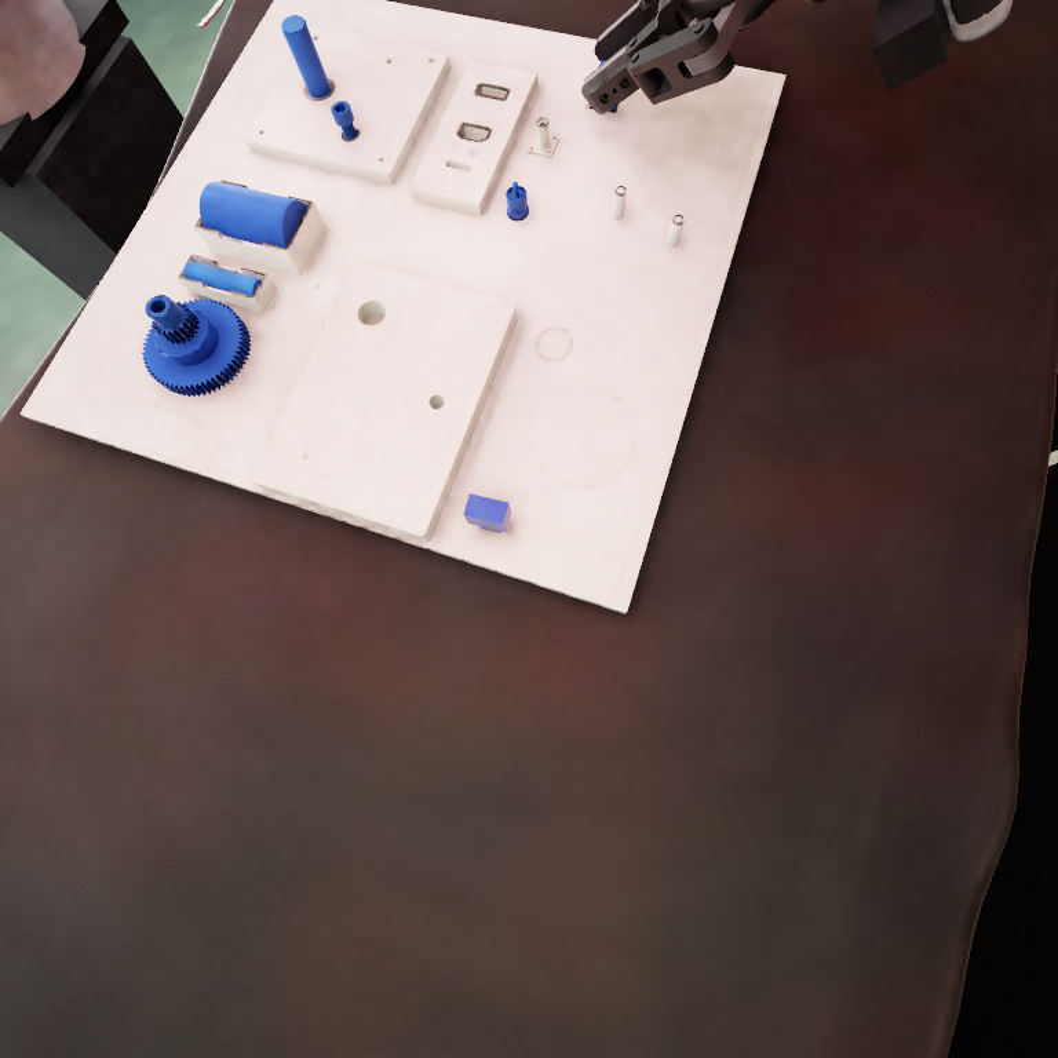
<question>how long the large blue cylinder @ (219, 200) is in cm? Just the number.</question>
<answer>5.9</answer>
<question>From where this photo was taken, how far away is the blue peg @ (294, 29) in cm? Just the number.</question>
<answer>35.8</answer>
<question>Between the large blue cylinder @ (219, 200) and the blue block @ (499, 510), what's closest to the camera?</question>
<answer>blue block</answer>
